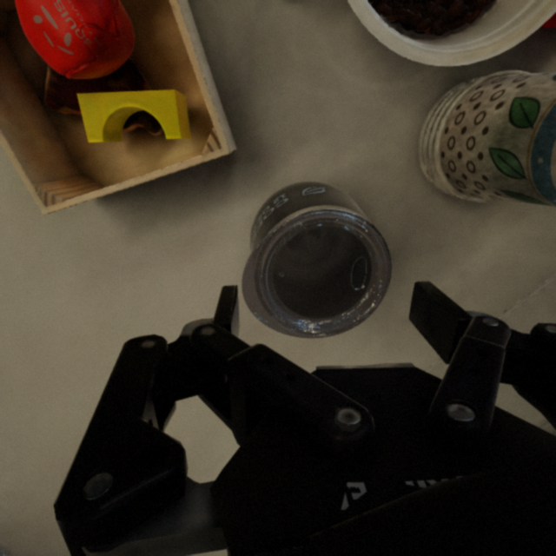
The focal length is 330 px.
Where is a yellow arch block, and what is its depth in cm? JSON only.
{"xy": [101, 115], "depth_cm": 20.9}
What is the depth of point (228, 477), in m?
0.067
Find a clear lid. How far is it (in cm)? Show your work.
Location: (304, 240)
Endpoints: (242, 274), (390, 274)
Apparent size = 390 - 242 = 148 px
True size ≈ 8.3 cm
Depth = focal length × true size / apparent size = 330 × 8.3 / 148 = 18.5 cm
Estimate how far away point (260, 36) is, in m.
0.237
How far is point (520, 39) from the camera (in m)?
0.194
